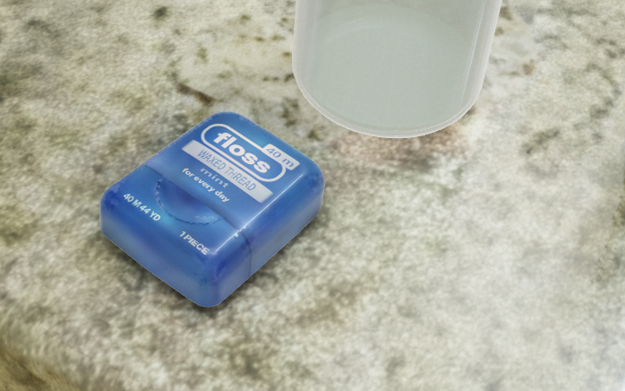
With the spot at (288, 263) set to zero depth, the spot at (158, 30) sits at 6 cm.
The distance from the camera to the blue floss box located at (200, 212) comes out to 31 cm.
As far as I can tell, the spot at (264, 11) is 40 cm from the camera.
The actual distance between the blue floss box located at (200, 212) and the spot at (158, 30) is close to 10 cm.
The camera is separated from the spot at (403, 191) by 35 cm.
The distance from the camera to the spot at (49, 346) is 31 cm.
